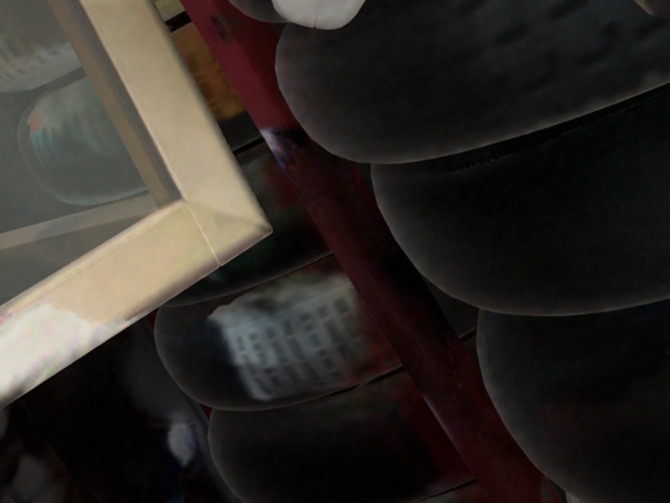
Query: Distance from camera to the point at <217, 302>: does it exceed 65cm?
Result: Yes
Query: Distance from camera to the point at <536, 393>: does it exceed 40cm?
Result: Yes
Query: Distance from camera to the point at <198, 390>: does it exceed 200cm?
Result: No
Query: Distance from camera to the point at <394, 213>: does it exceed 100cm?
Result: No
Query: Distance from camera to the point at <431, 208>: does it exceed 40cm?
Result: Yes
Query: Distance from camera to the point at <430, 16>: does it exceed 150cm?
Result: No
